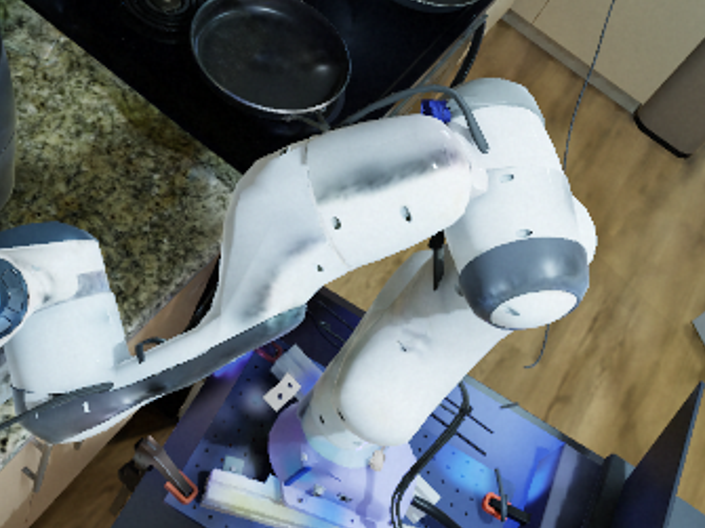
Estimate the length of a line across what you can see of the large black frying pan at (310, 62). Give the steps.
Actual size ~ 27.6 cm
Edges: (189, 27), (348, 80)
Size in pixels = sqrt((348 - 189)**2 + (80 - 27)**2) = 168 px
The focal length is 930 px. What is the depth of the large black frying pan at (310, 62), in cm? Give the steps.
Distance = focal length * actual size / size in pixels = 930 * 27.6 / 168 = 152.8 cm
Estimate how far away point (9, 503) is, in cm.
152.1
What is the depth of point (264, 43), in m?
1.59
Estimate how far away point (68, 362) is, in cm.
74.7
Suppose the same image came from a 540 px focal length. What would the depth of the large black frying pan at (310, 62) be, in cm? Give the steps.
Distance = focal length * actual size / size in pixels = 540 * 27.6 / 168 = 88.7 cm
